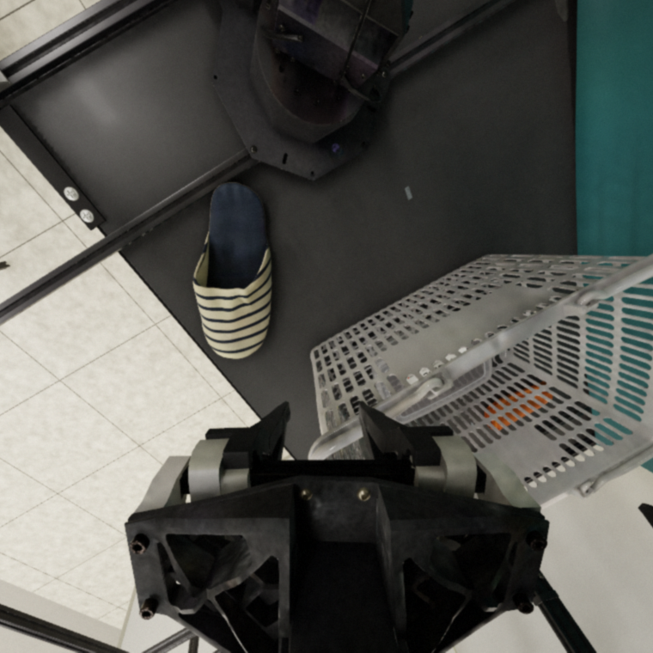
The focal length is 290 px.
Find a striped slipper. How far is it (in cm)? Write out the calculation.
Position in the image: (241, 329)
Edges: (232, 182), (232, 358)
Apparent span = 358 - 182 = 176 px
True span ~ 25.0 cm
Distance from the camera = focal length * true span / apparent span = 290 * 25.0 / 176 = 41.2 cm
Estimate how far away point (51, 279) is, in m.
0.375
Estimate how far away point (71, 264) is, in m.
0.368
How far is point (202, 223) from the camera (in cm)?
40.1
